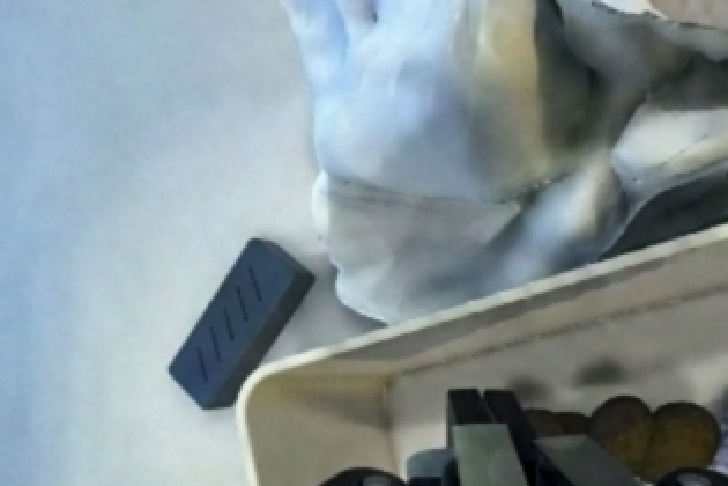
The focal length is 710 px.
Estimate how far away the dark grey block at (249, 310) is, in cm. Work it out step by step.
True span ≈ 12.8 cm
Endpoints: (191, 397), (288, 252)
Apparent span = √((288 − 191)² + (397 − 252)²) = 174 px
Distance from the camera = focal length × true span / apparent span = 710 × 12.8 / 174 = 52.2 cm
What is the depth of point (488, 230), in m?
0.325
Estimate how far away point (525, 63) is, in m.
0.243
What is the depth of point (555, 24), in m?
0.262
